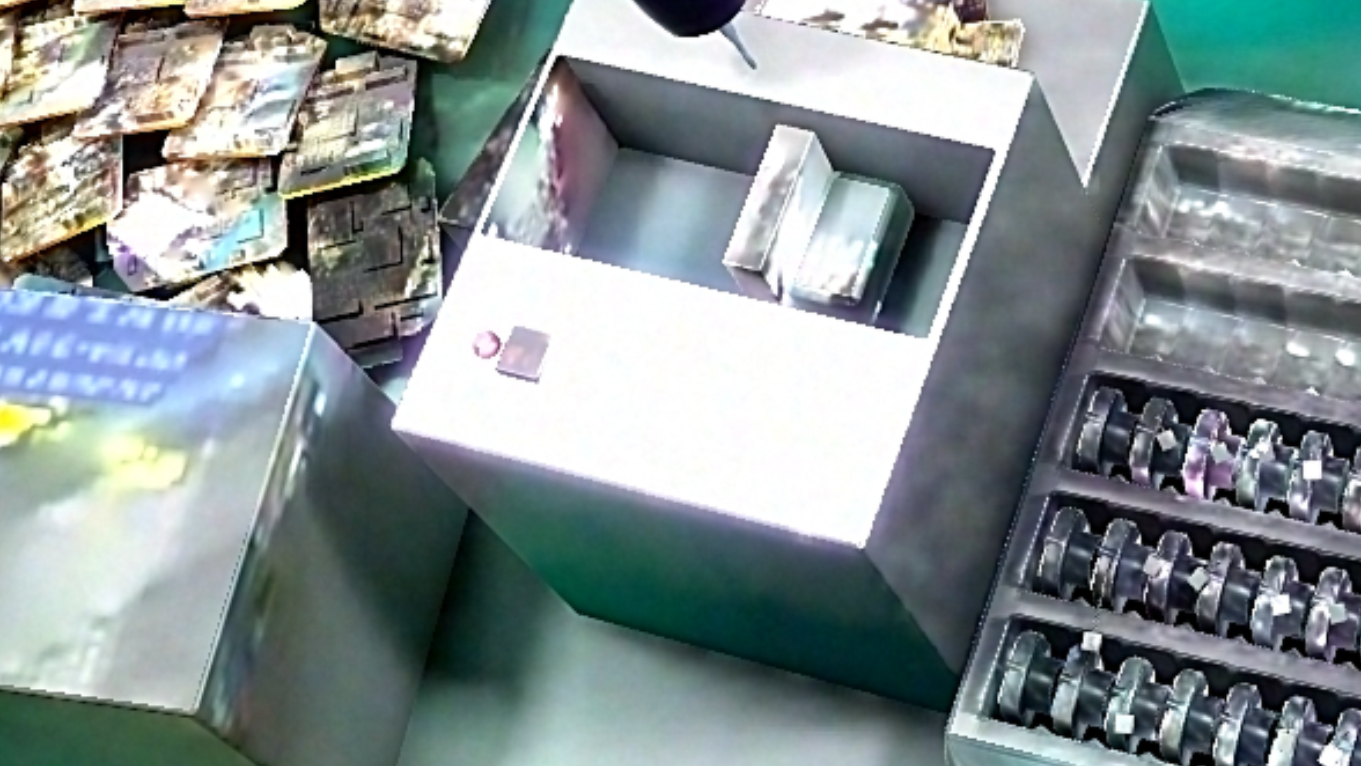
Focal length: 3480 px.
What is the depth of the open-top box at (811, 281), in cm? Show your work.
True size ≈ 15.7 cm
Opposite edges: (502, 166), (1059, 375)
Apparent size = √((1059 - 502)² + (375 - 166)²) = 595 px
Distance from the camera = focal length · true size / apparent size = 3480 · 15.7 / 595 = 91.8 cm
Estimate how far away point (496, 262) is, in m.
0.87
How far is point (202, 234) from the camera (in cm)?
104.5
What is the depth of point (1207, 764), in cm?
89.9
